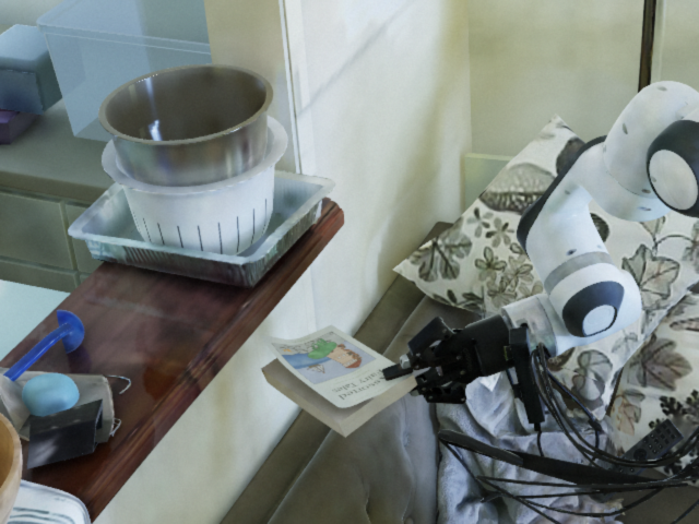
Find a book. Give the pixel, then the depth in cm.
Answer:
(316,379), 195.3 cm

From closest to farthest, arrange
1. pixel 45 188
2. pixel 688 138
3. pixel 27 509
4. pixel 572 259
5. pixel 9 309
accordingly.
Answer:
pixel 688 138, pixel 27 509, pixel 572 259, pixel 9 309, pixel 45 188

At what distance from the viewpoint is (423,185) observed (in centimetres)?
275.7

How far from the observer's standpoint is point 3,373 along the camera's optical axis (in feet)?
6.178

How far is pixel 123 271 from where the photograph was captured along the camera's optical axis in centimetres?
208.6

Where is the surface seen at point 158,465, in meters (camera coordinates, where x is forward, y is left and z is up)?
(1.975, 0.260, -0.278)

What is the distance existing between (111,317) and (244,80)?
0.391m

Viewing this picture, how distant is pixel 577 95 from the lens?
2.824 meters

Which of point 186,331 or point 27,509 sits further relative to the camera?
point 186,331

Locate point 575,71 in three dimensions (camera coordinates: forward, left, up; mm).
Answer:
(2799, -436, 368)

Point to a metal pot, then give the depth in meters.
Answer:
(198, 132), 2.143 meters

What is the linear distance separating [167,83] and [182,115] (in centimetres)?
5.4

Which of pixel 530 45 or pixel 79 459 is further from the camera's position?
pixel 530 45

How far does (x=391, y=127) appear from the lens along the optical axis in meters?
2.559

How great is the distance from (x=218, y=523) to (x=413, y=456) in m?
0.374

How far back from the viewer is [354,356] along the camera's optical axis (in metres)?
2.002

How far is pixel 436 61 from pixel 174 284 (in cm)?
88.2

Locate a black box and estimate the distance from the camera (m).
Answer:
(68, 442), 1.711 m

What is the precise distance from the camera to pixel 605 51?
2.750 m

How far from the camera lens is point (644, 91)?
1.617 meters
